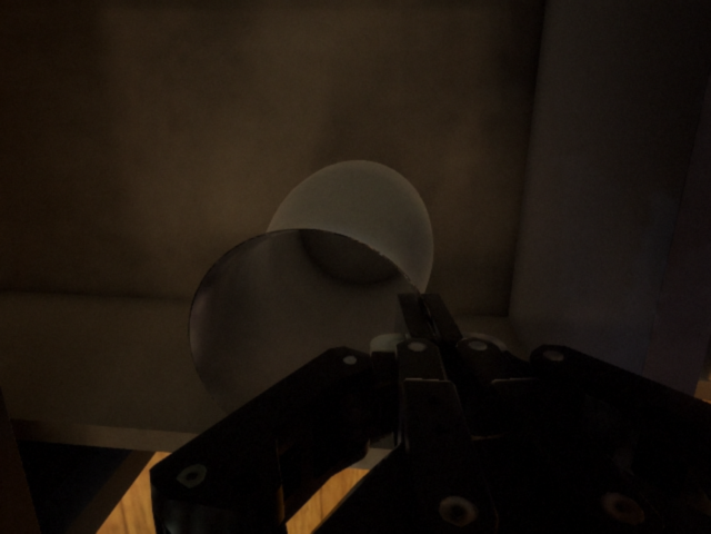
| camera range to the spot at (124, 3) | 12 in |
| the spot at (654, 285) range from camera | 6 in |
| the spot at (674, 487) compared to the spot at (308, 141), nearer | The spot at (674, 487) |
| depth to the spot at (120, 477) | 10 in |
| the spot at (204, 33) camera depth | 12 in |
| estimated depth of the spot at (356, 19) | 12 in |
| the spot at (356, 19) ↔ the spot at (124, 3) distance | 6 in |
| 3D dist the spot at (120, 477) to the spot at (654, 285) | 11 in |
